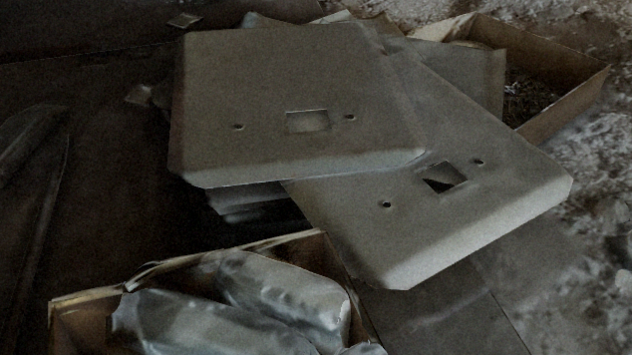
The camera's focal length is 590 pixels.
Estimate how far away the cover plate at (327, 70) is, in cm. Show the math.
Actual size: about 14.6 cm
Opposite edges: (171, 111), (407, 98)
Size in the image = sqrt((407 - 171)^2 + (111 - 98)^2) = 236 px
Distance = focal length * actual size / size in the image = 590 * 14.6 / 236 = 36.5 cm
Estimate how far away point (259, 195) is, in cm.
32.8
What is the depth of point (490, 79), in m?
0.42
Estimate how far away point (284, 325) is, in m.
0.23
